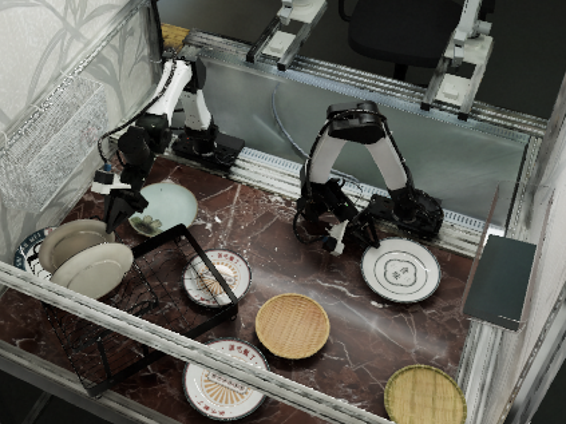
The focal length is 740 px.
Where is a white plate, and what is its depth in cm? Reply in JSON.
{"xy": [391, 278], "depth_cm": 189.9}
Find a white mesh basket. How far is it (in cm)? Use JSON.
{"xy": [98, 115], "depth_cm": 198.1}
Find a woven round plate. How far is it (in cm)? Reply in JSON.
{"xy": [292, 319], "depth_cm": 182.0}
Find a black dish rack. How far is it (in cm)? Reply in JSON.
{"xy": [158, 238], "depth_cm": 194.1}
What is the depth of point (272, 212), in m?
2.082
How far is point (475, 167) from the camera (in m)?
2.188
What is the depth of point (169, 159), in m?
2.272
